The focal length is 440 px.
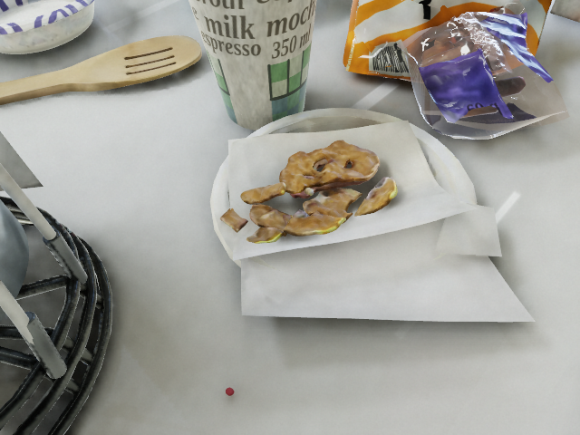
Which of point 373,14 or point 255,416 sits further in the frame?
point 373,14

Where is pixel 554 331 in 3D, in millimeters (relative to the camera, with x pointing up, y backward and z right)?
(-55, -214, 128)

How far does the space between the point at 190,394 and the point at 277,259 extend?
0.249ft

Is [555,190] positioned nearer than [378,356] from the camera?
No

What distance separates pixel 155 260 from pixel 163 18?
279 millimetres

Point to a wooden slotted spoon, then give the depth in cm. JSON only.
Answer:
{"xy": [156, 50], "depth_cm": 37.4}

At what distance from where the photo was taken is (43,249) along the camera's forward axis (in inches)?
10.12

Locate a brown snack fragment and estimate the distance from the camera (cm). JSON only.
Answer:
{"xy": [333, 205], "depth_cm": 24.9}

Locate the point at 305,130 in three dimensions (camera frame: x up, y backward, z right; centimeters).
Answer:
(5.8, -29.8, 1.1)

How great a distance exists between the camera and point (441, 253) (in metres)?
0.226

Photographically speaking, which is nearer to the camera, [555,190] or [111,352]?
[111,352]

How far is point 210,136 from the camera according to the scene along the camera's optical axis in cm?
31.3

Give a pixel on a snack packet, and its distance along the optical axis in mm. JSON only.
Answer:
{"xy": [472, 70], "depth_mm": 282}

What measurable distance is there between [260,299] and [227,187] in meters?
0.082

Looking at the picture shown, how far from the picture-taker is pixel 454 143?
0.298m

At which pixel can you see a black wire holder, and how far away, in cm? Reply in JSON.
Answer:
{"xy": [83, 264], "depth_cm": 22.6}

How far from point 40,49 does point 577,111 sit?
0.435 metres

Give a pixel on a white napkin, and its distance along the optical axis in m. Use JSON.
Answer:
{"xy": [389, 258], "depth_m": 0.228}

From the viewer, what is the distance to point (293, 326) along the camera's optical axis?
22.1 centimetres

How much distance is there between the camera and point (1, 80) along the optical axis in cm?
36.8

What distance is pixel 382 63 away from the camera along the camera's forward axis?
337 mm

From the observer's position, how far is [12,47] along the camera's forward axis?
38.0cm
